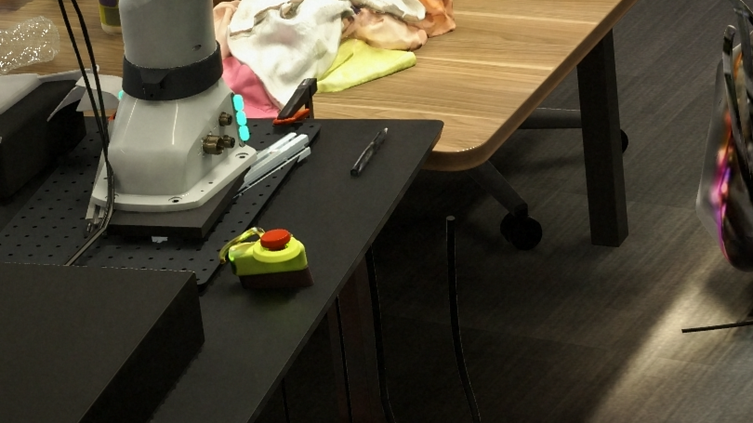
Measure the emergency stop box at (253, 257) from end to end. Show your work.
Real size ≈ 10.2 cm
Opposite edges: (219, 259), (305, 256)
Size in the image = √((305 − 219)² + (259 − 256)²) = 86 px
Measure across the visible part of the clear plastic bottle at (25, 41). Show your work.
Real size ≈ 5.9 cm
Opposite edges: (19, 23), (32, 63)
Size in the image = √((32 − 19)² + (63 − 23)²) = 42 px
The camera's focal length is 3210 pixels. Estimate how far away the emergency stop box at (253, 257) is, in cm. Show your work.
Depth = focal length × real size / size in the image = 3210 × 10.2 / 86 = 380.7 cm
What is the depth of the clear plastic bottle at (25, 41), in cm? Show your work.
Depth = focal length × real size / size in the image = 3210 × 5.9 / 42 = 450.9 cm
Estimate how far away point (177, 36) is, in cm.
379.8
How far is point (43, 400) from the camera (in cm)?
326.7
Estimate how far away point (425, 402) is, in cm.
490.7
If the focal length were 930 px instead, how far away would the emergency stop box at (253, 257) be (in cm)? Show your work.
Depth = focal length × real size / size in the image = 930 × 10.2 / 86 = 110.3 cm
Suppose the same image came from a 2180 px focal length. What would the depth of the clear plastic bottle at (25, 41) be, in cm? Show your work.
Depth = focal length × real size / size in the image = 2180 × 5.9 / 42 = 306.2 cm
